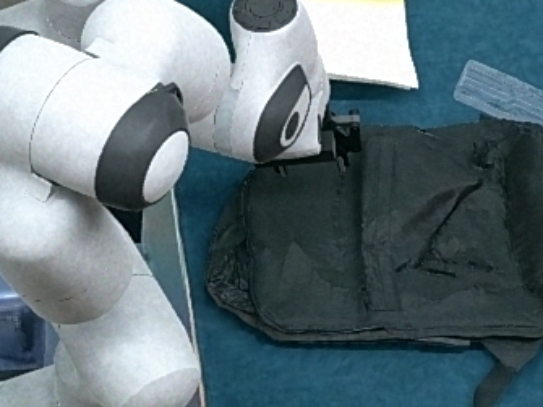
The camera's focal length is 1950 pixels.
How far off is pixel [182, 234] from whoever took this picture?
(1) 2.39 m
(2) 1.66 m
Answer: (1)
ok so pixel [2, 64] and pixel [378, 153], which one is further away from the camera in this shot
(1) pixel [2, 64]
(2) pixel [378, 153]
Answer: (2)
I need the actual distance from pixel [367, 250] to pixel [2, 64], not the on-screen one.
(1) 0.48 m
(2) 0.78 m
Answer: (2)
